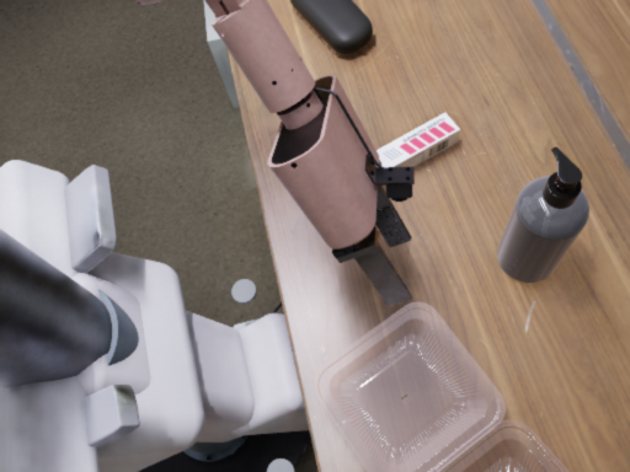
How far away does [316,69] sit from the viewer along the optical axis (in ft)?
2.825

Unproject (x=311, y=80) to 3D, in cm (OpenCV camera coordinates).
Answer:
(-0.3, -12.9, 48.4)

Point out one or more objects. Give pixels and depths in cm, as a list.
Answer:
- dispenser bottle (518,248): 62.4 cm

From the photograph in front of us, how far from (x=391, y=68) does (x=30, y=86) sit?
5.637 ft

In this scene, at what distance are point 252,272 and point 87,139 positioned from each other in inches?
30.55

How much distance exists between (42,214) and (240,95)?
1.074ft

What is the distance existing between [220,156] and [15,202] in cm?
109.7

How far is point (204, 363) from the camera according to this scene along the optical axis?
1010 millimetres

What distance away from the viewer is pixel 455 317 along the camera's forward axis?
68.2 centimetres

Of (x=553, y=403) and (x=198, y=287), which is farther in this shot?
(x=198, y=287)

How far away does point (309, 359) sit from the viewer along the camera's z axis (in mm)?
681

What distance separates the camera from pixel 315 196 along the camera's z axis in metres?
0.466

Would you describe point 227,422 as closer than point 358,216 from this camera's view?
No

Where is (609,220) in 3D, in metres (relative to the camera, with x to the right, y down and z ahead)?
(0.357, -0.019, 0.709)

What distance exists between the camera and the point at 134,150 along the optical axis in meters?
1.928

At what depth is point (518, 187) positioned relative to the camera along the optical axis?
2.434 ft

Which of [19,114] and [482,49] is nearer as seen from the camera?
[482,49]

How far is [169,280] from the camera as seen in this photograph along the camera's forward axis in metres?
0.978
